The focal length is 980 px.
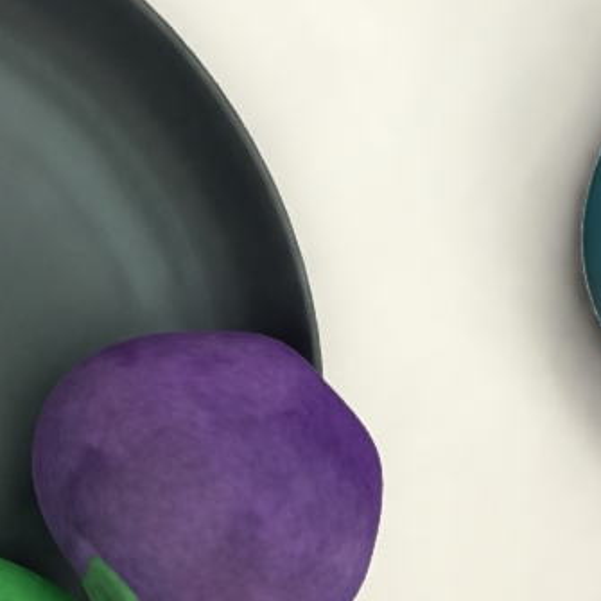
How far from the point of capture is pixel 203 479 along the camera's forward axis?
0.597ft

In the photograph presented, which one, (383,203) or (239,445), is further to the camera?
(383,203)

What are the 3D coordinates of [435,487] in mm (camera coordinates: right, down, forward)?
(41, 57, 298)

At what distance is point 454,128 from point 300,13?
0.186ft

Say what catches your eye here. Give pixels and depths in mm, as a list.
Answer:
- purple fruit (255, 551): 180 mm

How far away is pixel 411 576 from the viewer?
0.975 ft

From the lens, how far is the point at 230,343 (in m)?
0.211

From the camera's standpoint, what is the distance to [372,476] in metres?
0.206

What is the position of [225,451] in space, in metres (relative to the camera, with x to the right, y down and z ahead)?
(-0.015, 0.029, 0.186)

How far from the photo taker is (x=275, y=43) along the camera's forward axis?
0.873 feet

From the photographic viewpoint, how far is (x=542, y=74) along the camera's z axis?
0.300 meters

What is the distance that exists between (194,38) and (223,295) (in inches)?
2.65

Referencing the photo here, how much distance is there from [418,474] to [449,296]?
5.4 centimetres

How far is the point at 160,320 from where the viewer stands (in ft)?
0.828

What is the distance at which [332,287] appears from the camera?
0.279m

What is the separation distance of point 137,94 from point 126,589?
11.7cm
